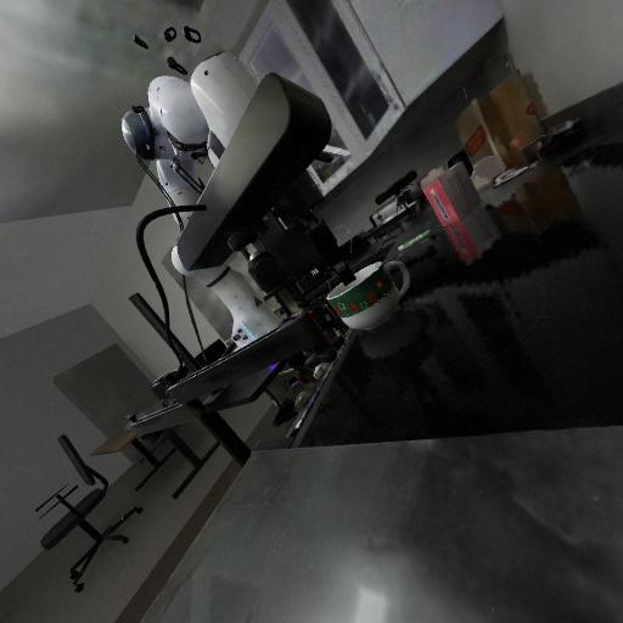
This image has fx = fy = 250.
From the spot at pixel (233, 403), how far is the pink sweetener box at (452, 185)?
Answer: around 91.7 centimeters
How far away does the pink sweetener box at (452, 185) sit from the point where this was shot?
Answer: around 79.8 centimeters
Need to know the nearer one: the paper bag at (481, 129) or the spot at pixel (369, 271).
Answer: the spot at pixel (369, 271)
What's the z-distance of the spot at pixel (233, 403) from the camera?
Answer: around 60.2 centimeters
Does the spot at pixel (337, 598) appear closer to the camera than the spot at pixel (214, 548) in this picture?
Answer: yes
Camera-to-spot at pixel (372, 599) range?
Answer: around 13.2 centimeters
